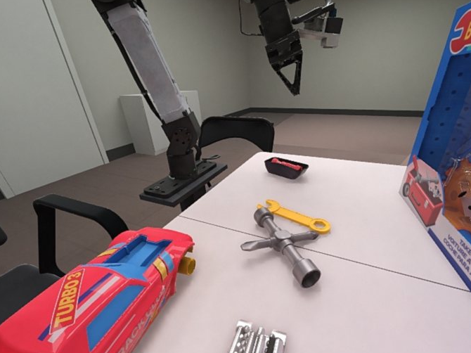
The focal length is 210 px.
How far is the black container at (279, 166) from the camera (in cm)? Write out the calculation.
Physical size ≈ 10.5 cm
Edges: (264, 163), (303, 172)
Size in the image = √((303 − 264)² + (172 − 163)²) = 40 px
Distance from the camera = focal length × physical size / size in the image = 210 × 10.5 / 40 = 55.1 cm
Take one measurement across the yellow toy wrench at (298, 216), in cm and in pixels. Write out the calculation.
Physical size ≈ 13.3 cm
Edges: (265, 202), (330, 230)
Size in the image = √((330 − 265)² + (230 − 202)²) = 71 px
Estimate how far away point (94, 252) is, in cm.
133.3
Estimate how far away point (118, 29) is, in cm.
35.9
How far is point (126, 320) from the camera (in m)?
0.176
